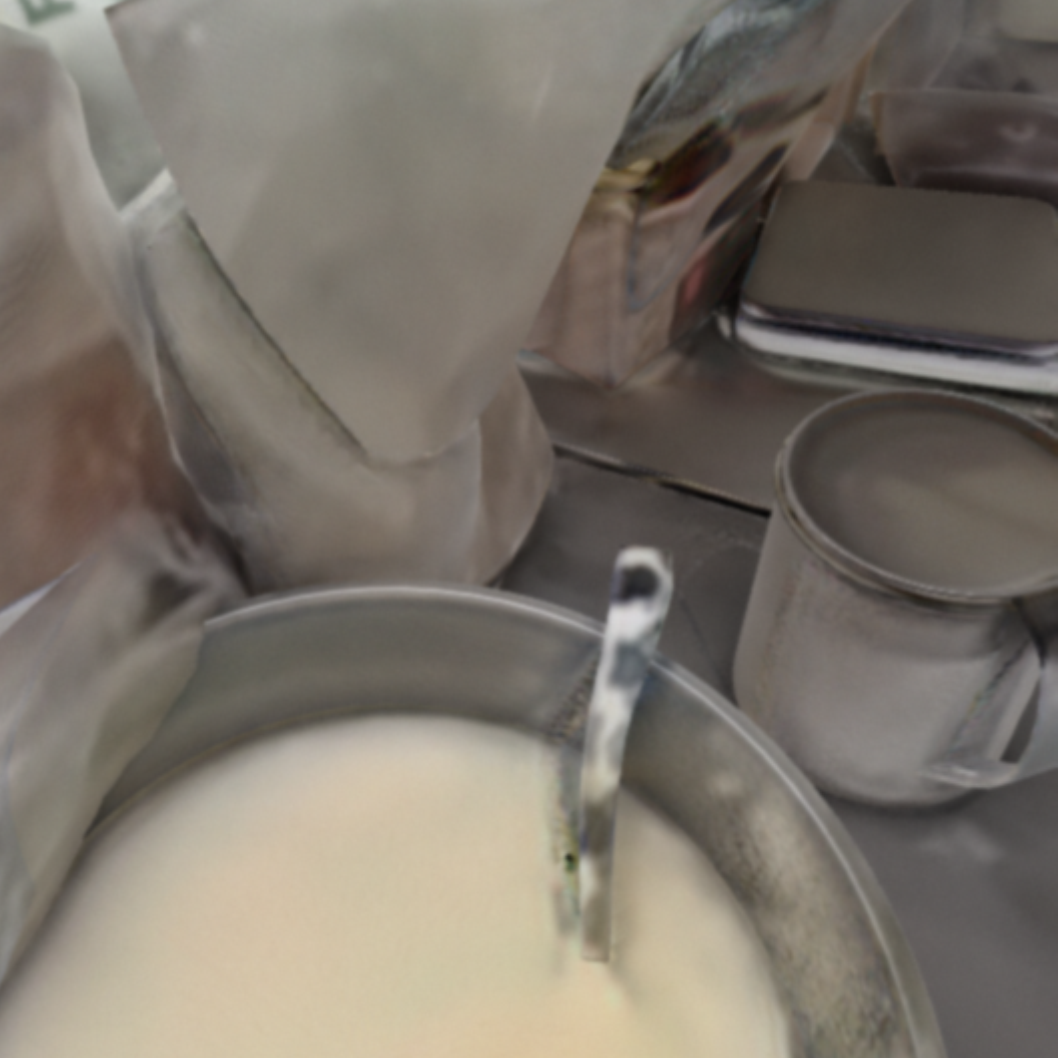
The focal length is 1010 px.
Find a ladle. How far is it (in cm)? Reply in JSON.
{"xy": [632, 606], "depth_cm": 27.7}
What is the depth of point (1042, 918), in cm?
28.9
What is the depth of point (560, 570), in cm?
40.6
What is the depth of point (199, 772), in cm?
30.5
